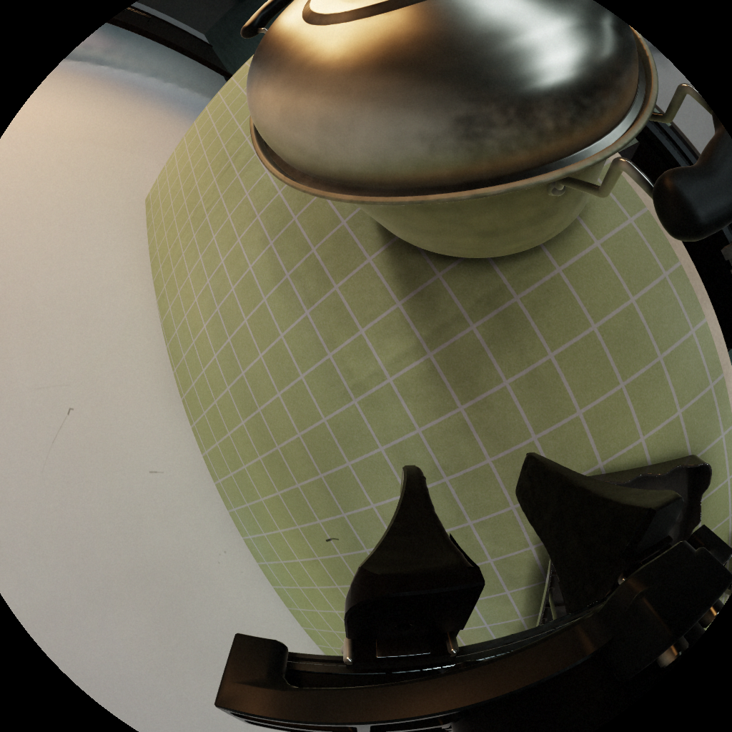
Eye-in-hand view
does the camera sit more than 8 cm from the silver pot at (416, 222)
Yes
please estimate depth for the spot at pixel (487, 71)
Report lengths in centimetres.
Approximately 4.8 cm
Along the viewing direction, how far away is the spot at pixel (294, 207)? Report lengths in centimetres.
Approximately 27.3 cm
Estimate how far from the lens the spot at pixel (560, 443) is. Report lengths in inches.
Approximately 7.1 in
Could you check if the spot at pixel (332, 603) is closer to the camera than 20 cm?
No
